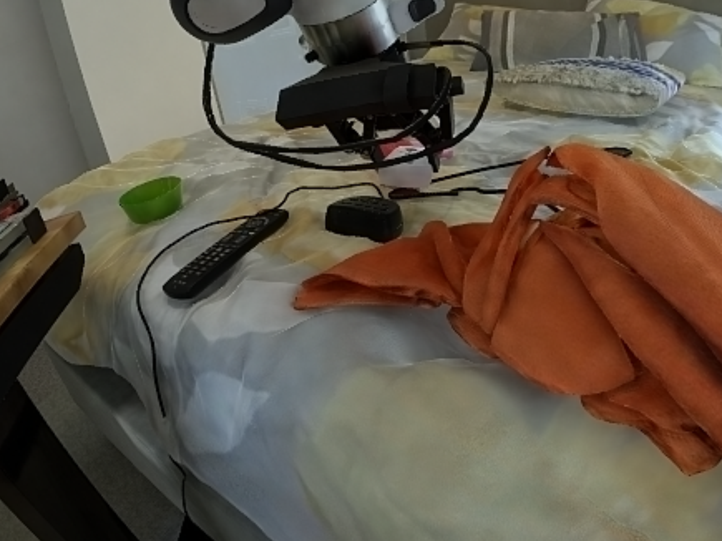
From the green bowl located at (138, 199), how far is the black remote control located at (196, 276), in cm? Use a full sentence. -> Measured point to point, the green bowl located at (138, 199) and the black remote control located at (196, 276) are 39.5 centimeters apart.
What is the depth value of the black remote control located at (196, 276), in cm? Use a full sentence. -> From the lens, the black remote control located at (196, 276) is about 56.9 centimeters away.
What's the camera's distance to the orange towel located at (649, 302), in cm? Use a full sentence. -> Seen from the camera, the orange towel located at (649, 302) lies at a depth of 28.0 centimeters.
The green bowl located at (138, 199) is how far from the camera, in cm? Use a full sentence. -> The green bowl located at (138, 199) is at a depth of 86.5 centimeters.
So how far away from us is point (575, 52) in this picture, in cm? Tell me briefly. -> The distance between the lens and point (575, 52) is 152.4 centimeters.
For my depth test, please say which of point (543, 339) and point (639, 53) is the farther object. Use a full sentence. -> Depth comparison of point (543, 339) and point (639, 53): the farther is point (639, 53).
